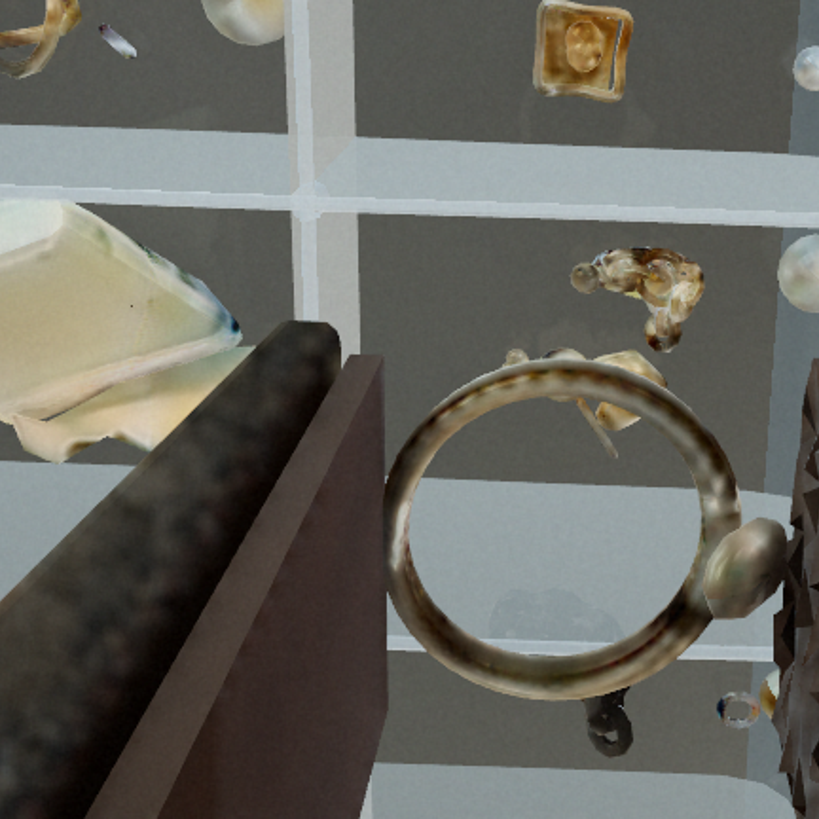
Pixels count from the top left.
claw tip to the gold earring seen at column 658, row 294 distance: 8.3 centimetres
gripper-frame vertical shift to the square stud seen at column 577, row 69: up by 2.1 centimetres
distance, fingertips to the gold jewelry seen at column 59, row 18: 10.7 centimetres
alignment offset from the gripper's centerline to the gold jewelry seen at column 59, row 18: left by 6.0 centimetres, up by 2.7 centimetres
